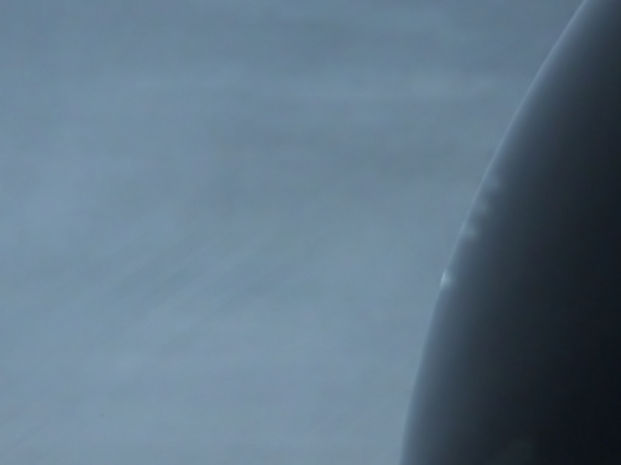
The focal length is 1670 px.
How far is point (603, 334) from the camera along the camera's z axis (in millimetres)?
74

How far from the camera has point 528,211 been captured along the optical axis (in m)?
0.09

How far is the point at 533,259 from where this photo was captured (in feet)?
0.27

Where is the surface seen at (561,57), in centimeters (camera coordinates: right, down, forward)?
(1.4, -1.0, 9.3)

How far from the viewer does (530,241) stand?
84mm

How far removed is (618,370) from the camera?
0.235ft

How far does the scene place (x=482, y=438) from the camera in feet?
0.27

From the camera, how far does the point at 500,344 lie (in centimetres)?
8.4

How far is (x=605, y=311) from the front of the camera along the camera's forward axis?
0.243 feet

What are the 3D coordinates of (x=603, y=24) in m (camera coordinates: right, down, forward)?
(0.015, -0.011, 0.088)

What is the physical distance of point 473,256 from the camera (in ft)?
0.31
